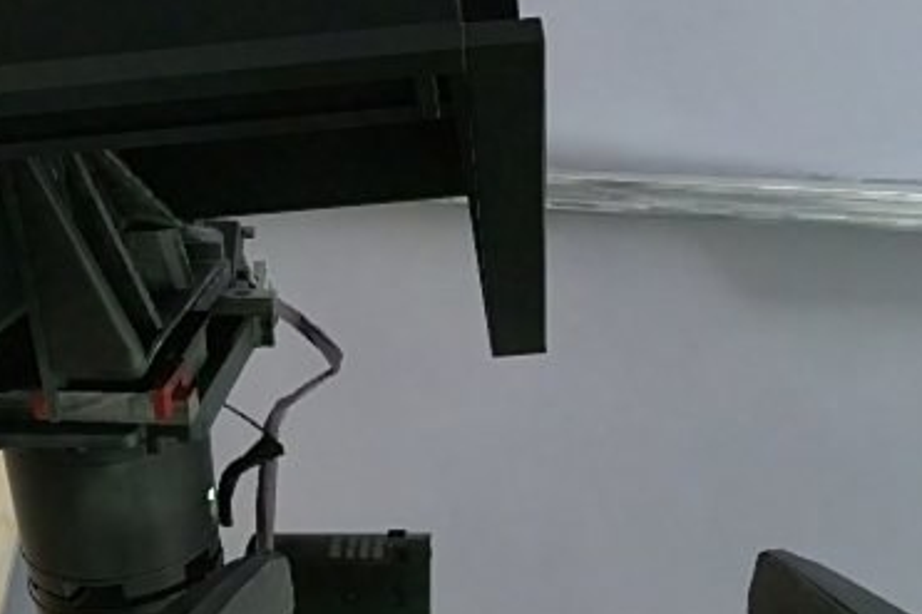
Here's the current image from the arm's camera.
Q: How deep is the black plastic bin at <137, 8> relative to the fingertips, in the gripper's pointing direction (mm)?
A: About 30 mm.
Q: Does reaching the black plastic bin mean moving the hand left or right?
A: Should be left.
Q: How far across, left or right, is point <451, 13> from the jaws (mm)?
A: Estimate: 10 mm to the left.
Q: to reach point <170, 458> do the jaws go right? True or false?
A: false
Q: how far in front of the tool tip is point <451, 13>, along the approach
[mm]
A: About 27 mm, forward only.
